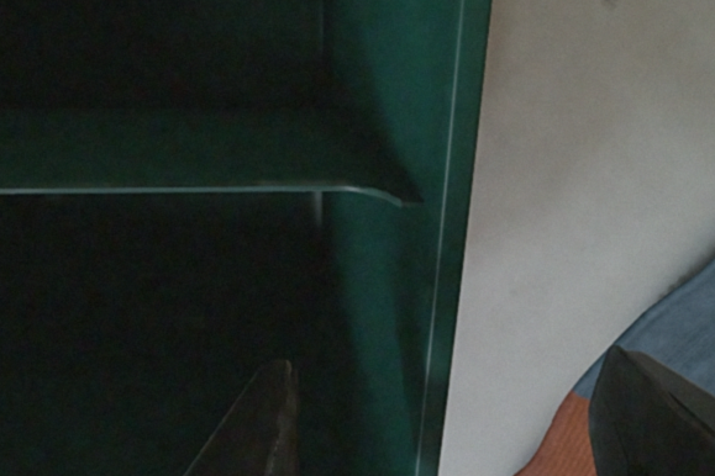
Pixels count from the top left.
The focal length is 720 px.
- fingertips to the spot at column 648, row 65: 117 mm.
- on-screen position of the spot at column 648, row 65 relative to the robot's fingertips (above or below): Above.
